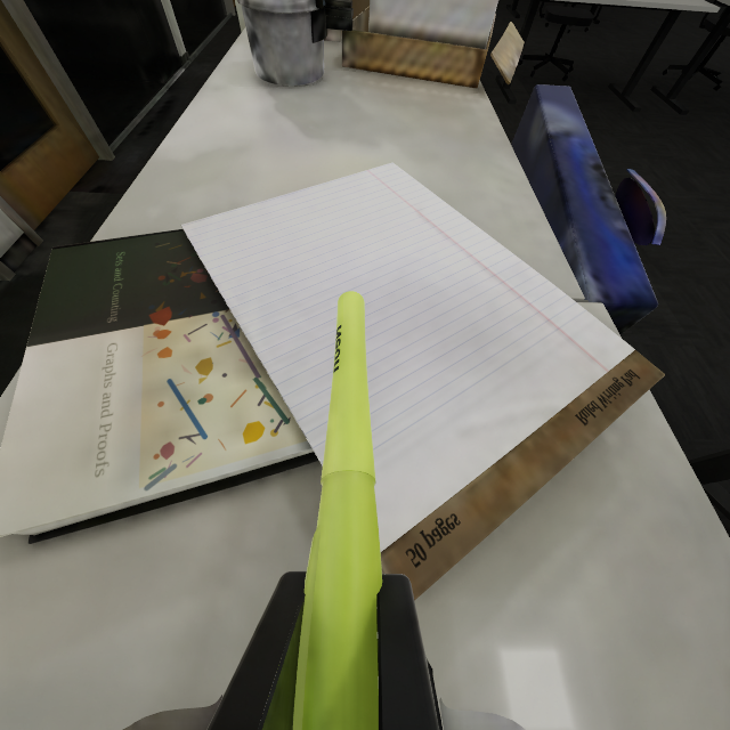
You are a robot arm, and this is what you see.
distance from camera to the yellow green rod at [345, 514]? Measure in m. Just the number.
0.064
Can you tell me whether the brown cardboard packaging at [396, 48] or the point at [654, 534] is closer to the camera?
point at [654, 534]
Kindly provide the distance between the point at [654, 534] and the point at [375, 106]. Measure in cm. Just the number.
60.0
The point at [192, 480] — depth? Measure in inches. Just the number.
6.3
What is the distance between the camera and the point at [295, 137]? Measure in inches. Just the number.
16.5
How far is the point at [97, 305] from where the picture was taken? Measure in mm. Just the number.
216
